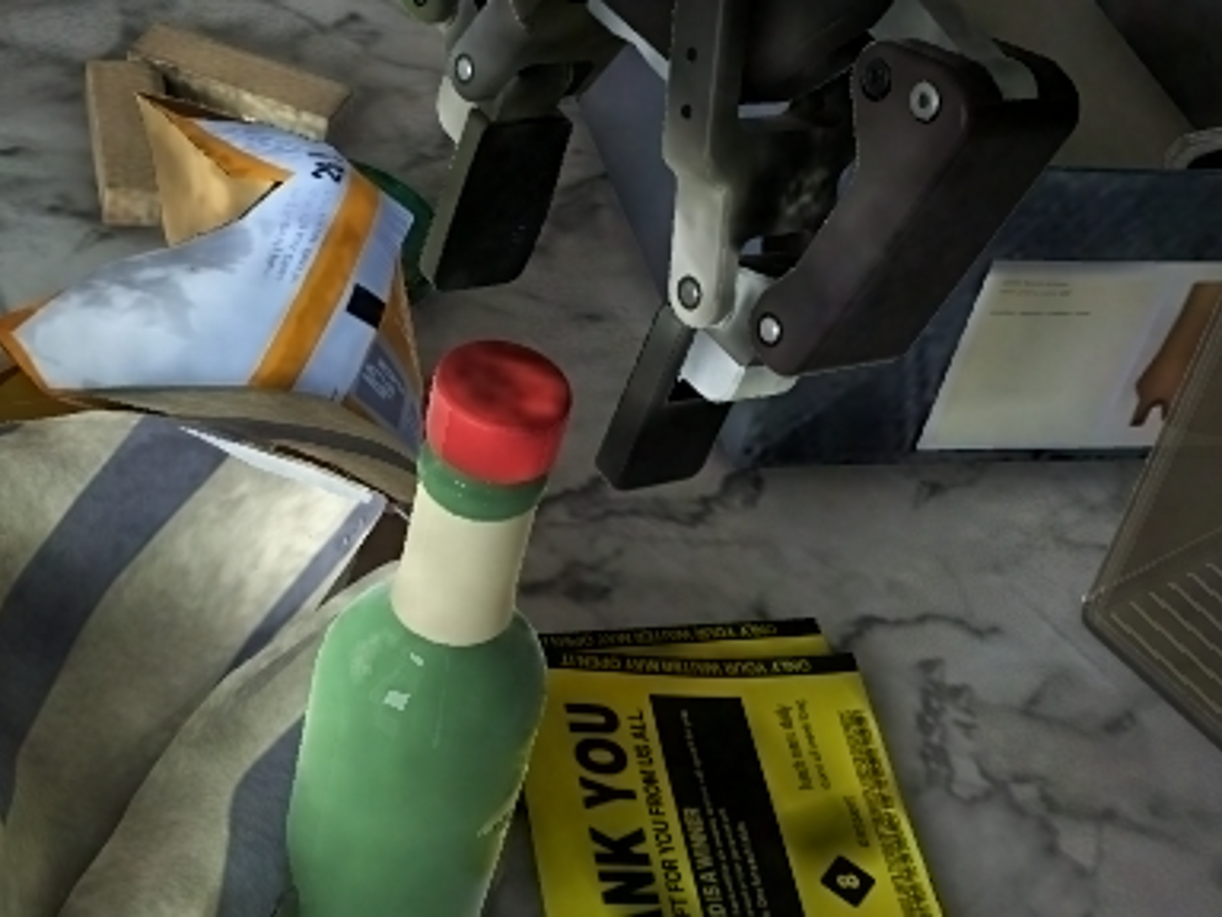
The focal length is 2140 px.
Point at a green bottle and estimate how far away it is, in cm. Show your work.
Pixel: (408, 759)
Opposite edges: (315, 670), (543, 713)
Span in pixels = sqrt((543 - 315)**2 + (713 - 670)**2) = 232 px
Actual span ~ 4.8 cm
Distance from the camera = focal length * actual span / span in pixels = 2140 * 4.8 / 232 = 44.3 cm
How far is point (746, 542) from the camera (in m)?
0.64
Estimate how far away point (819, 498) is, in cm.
66.6
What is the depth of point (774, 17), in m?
0.33
